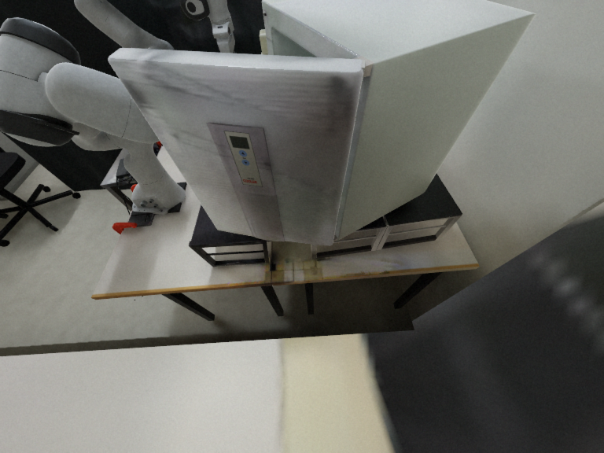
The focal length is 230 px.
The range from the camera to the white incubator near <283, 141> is 35.9 cm.
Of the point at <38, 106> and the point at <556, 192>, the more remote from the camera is the point at <556, 192>.
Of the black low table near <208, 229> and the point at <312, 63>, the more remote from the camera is the black low table near <208, 229>.
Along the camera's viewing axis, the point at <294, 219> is 53.8 cm out.
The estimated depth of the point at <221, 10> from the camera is 91.8 cm.
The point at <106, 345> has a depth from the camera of 138.8 cm.
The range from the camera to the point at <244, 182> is 45.8 cm.
